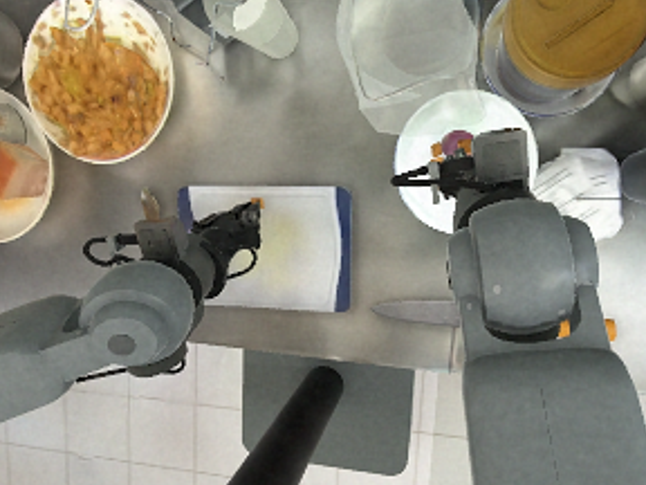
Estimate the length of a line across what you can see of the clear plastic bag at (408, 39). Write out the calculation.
Actual size ≈ 17.8 cm
Opposite edges: (338, 48), (477, 32)
Apparent size = √((477 - 338)² + (48 - 32)²) = 140 px
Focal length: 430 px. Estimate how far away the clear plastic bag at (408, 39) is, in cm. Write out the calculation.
Distance from the camera = focal length × actual size / apparent size = 430 × 17.8 / 140 = 54.7 cm
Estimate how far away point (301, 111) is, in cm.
67.5
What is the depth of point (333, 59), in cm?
65.8
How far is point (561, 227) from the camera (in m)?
0.271
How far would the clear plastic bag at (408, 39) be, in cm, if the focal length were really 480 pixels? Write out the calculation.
Distance from the camera = focal length × actual size / apparent size = 480 × 17.8 / 140 = 61.0 cm
